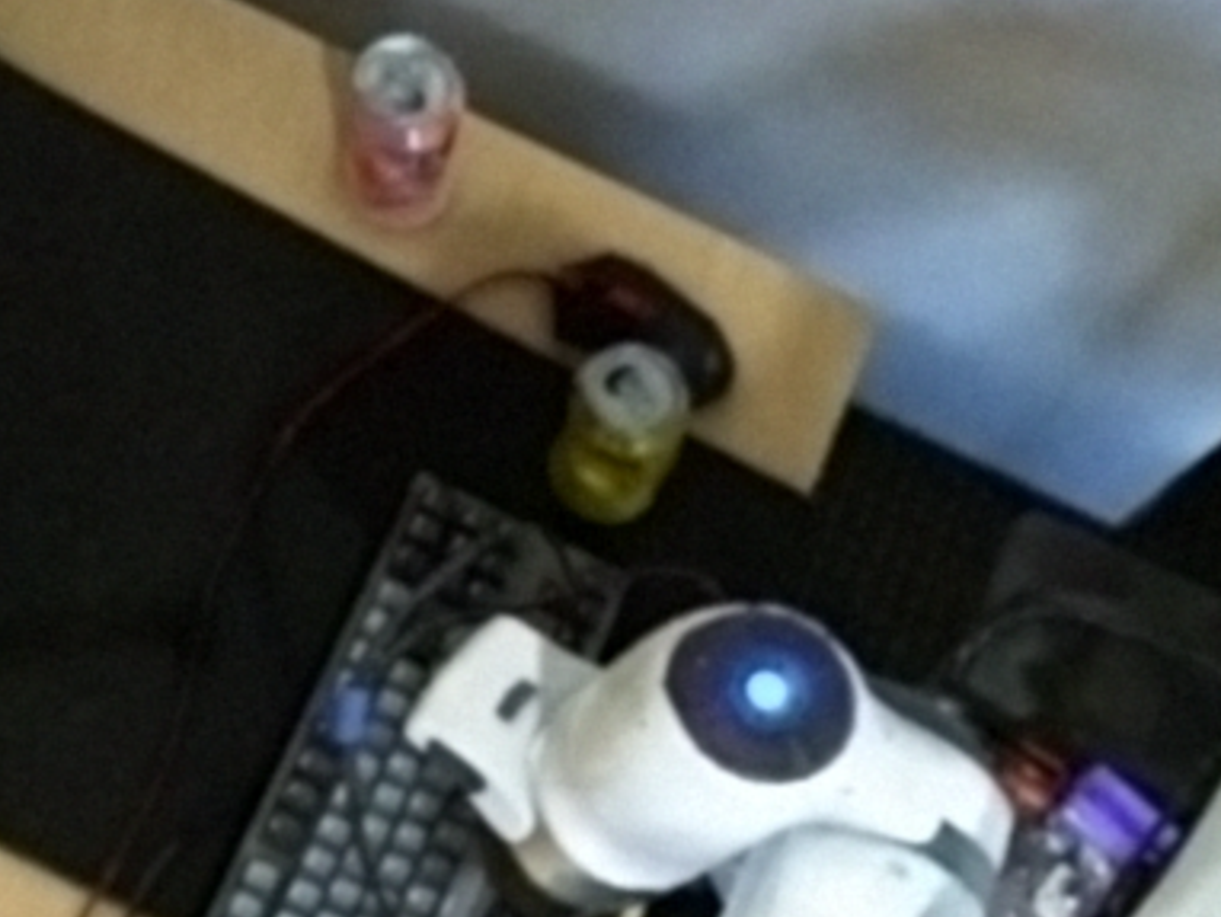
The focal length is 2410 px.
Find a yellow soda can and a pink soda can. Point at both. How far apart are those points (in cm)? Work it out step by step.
Yellow soda can: pixel (640, 448), depth ≈ 130.5 cm
Pink soda can: pixel (397, 164), depth ≈ 133.7 cm
Gap across the image ≈ 21.3 cm
Depth gap = 133.7 − 130.5 = 3.2 cm
Distance = √(gap across the image² + depth gap²) = √(21.3² + 3.2²) = 21.5 cm
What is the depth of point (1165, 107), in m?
1.77
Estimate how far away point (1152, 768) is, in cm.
149.6
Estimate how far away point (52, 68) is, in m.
1.38
